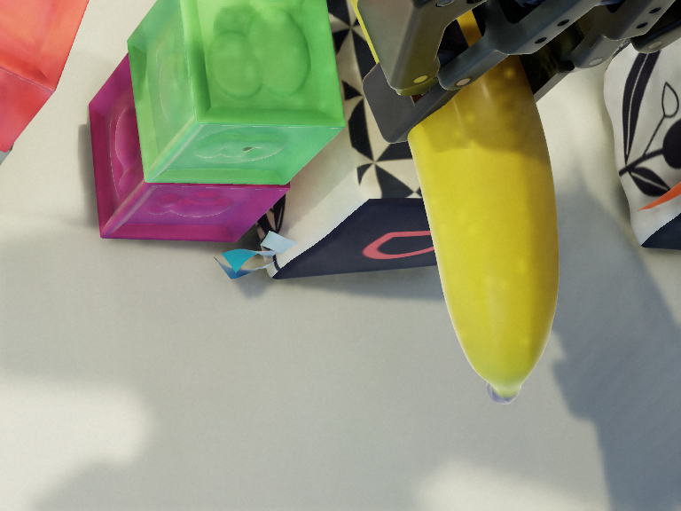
Q1. Hey, which is nearer the camera, the green block near (188, 60) or the banana near (512, 178)?
A1. the banana

Q2. What's the length of the vector from the green block near (188, 60) to the banana near (512, 178)?
A2. 155 mm

Q3. how far is the maroon block near (168, 208) from the surface at (203, 448) in real life
A3. 86 mm

